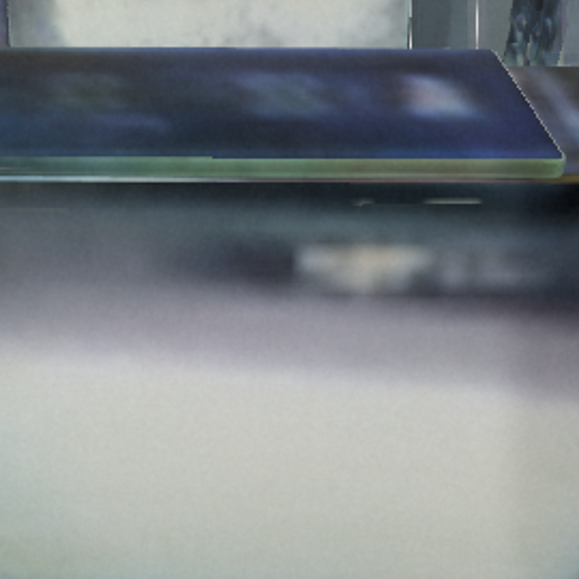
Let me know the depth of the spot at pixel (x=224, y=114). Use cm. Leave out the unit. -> 6.3
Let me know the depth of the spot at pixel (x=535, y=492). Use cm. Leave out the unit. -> 7.5
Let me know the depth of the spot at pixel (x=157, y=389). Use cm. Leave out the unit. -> 6.8
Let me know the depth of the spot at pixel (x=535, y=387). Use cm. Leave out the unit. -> 7.2
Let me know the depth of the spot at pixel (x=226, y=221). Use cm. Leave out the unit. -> 6.5
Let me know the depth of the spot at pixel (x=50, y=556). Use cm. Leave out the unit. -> 7.4
